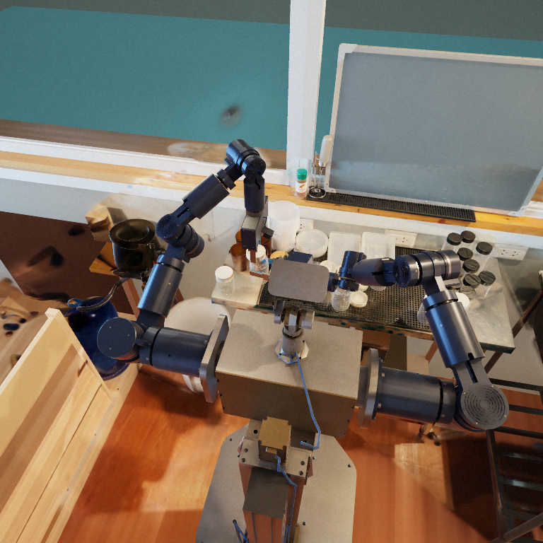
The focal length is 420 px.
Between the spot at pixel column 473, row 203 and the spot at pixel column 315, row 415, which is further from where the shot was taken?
the spot at pixel column 473, row 203
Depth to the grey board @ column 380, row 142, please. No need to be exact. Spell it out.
one hundred forty-four centimetres
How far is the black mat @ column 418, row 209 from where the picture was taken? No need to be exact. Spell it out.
one hundred fifty-five centimetres
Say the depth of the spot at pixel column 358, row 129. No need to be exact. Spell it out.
one hundred forty-two centimetres
